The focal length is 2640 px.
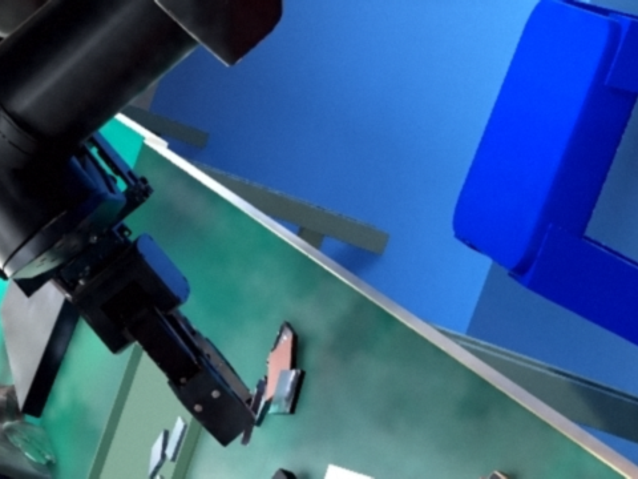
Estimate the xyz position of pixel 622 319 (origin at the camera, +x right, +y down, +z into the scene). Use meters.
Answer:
(0.296, 0.078, 2.574)

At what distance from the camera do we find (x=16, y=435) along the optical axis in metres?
2.71

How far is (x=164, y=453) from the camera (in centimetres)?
220.4

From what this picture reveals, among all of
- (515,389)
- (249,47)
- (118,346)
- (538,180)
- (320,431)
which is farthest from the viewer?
(538,180)

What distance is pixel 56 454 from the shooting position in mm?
2657

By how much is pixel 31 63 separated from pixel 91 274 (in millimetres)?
188

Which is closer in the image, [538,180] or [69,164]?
[69,164]

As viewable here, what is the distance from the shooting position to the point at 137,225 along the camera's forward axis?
2655mm

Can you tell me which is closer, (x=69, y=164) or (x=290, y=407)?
(x=69, y=164)

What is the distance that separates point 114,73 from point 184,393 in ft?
0.78

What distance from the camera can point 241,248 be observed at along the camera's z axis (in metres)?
2.21

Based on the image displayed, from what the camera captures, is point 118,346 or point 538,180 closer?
point 118,346

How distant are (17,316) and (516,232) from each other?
684 millimetres

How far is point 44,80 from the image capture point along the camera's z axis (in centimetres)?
150.6

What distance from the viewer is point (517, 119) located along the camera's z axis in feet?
8.88

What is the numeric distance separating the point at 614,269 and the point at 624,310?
0.138 ft

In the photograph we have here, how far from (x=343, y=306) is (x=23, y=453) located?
0.90 metres

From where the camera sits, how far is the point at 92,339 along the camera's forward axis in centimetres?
267.9

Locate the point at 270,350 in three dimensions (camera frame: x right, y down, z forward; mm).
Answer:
(-37, 84, 2013)

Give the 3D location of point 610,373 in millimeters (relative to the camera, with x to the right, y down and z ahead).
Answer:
(385, 176, 3485)

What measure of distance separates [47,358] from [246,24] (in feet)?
4.59

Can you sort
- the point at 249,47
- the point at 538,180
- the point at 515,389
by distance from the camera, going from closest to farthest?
the point at 249,47
the point at 515,389
the point at 538,180

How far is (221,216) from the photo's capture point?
2319 mm
